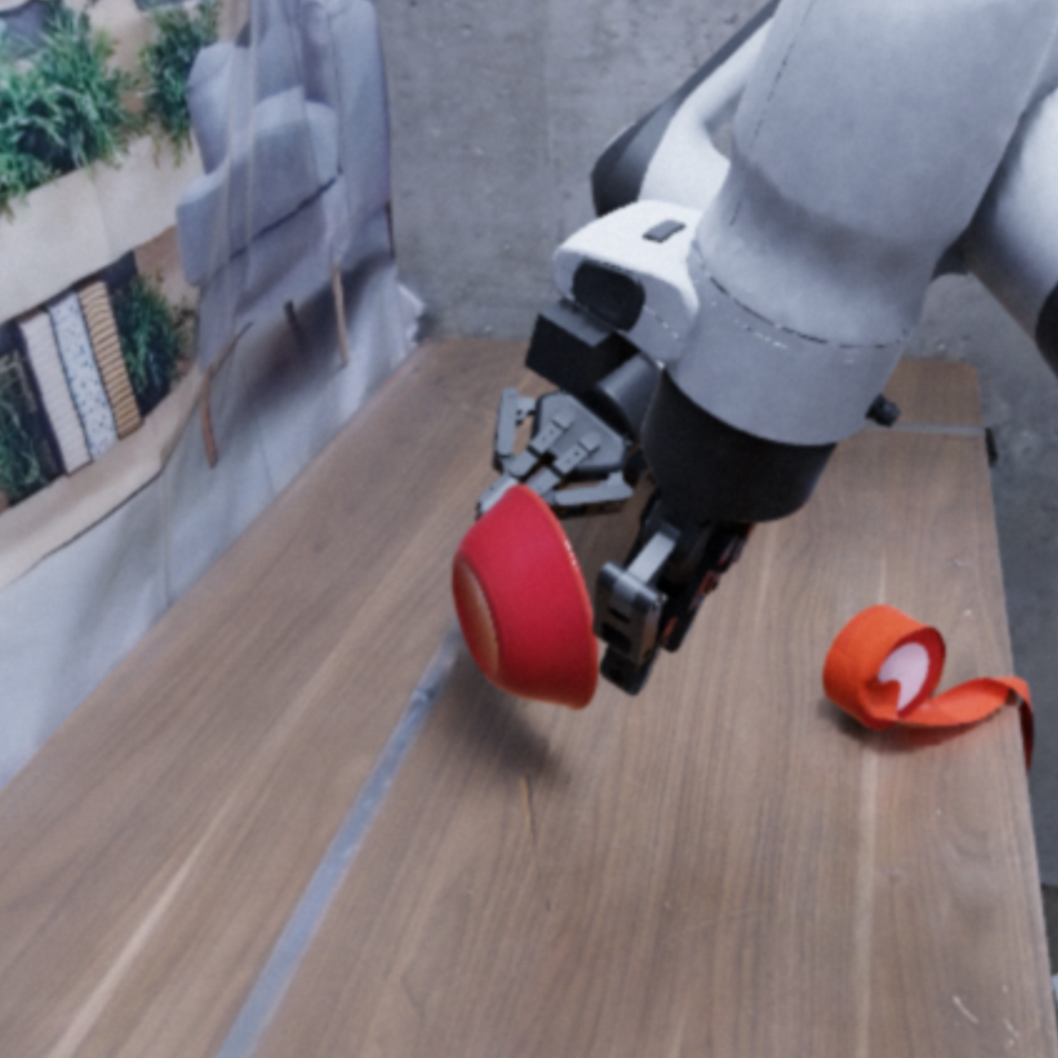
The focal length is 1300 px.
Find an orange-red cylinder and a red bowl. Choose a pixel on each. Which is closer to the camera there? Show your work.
Orange-red cylinder: at (869, 659), depth ≈ 96.0 cm
Red bowl: at (503, 616), depth ≈ 85.2 cm
Compare the depths: 85.2 < 96.0
Closer to the camera: red bowl
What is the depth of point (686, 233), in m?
0.50
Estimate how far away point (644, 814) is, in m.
0.92
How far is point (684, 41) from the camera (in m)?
1.57
